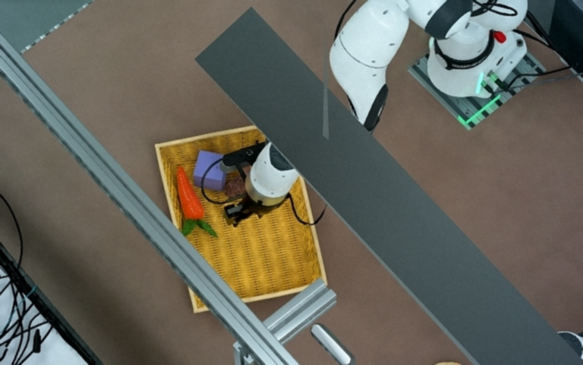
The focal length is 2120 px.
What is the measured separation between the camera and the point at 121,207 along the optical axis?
328.8 cm

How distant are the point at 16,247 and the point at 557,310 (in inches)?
45.10

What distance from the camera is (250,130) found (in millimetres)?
4529

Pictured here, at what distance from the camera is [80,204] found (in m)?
4.529

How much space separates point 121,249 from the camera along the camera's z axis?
4484 millimetres

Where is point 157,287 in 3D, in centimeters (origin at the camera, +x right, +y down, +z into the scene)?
(-28.1, 22.0, 444.7)

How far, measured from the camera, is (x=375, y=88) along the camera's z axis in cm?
402.5

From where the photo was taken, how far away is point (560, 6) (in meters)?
5.151

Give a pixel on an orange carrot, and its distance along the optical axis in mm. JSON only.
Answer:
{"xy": [187, 204], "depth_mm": 4474}

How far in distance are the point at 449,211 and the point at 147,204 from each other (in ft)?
4.483

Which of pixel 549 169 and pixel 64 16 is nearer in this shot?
pixel 549 169

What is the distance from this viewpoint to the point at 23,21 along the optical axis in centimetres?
556.6

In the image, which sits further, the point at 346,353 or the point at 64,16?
the point at 64,16

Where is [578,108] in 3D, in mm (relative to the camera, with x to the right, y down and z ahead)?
(624, -161, 4605)

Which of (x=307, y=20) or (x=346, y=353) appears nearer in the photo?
(x=346, y=353)

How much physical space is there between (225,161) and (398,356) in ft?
1.809

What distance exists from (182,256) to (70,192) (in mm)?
1342

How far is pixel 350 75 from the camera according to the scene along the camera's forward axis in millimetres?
4001
